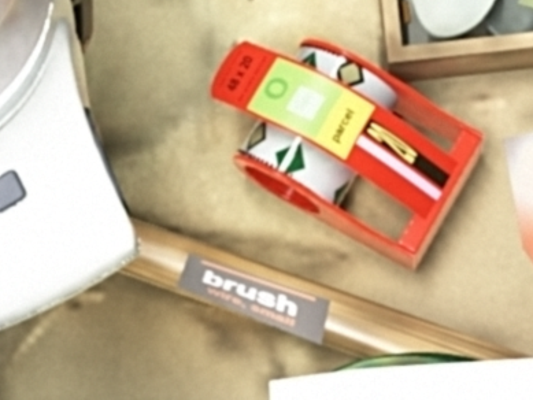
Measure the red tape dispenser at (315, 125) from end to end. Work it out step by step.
Real size ≈ 10.2 cm
Opposite edges: (218, 70), (452, 204)
Size in pixels = √((452 − 218)² + (204 − 70)²) = 270 px
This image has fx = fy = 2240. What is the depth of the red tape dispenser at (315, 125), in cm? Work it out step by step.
Distance = focal length × real size ÷ size in pixels = 2240 × 10.2 ÷ 270 = 84.6 cm
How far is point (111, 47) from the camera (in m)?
0.894
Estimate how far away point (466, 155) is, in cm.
84.9
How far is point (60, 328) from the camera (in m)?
0.867
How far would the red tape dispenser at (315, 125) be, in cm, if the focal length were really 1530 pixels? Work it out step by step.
Distance = focal length × real size ÷ size in pixels = 1530 × 10.2 ÷ 270 = 57.8 cm
